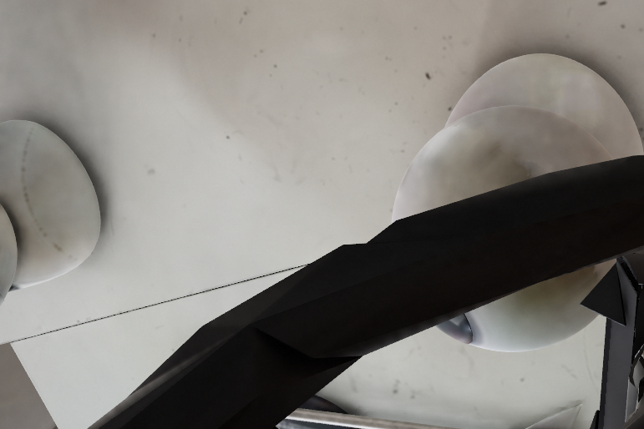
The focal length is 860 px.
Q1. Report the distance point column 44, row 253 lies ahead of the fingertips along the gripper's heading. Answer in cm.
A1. 19.7 centimetres

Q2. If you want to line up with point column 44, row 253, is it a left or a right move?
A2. left

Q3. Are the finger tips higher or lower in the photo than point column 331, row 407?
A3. higher

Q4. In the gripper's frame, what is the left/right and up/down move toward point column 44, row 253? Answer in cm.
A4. left 17.7 centimetres and down 4.3 centimetres

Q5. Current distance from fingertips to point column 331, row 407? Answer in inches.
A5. 9.9 inches

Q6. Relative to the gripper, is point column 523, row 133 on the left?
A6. nope

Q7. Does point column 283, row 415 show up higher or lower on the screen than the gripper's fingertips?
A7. lower

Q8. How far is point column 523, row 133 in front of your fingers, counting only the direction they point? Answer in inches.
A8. 2.9 inches

